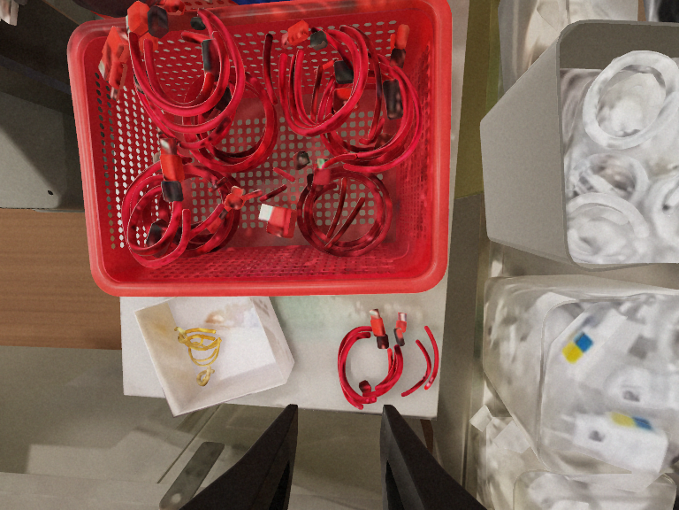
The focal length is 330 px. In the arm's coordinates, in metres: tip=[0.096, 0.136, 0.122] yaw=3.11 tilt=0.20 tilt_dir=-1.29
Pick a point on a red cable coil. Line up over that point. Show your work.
Red cable coil: at (119, 43)
Going straight down, the gripper lands at: (356, 296)
Offset right in the image ≈ -0.134 m
Offset up in the image ≈ 0.149 m
Image right, in the arm's axes = (cos(yaw), sin(yaw)) = (cos(3.11), sin(3.11)) = (-1.000, 0.032)
Image up, in the arm's axes = (-sin(yaw), cos(yaw)) = (-0.032, -1.000)
Move = offset right × image right + offset up × image up = -0.134 × (-1.000, 0.032) + 0.149 × (-0.032, -1.000) = (0.129, -0.153) m
Target = tip + move = (0.096, 0.136) + (0.129, -0.153) = (0.225, -0.017) m
Length of the move = √(0.129² + (-0.153)²) = 0.200 m
Lined up before the move (within 0.02 m)? 0.200 ≥ 0.02, so no
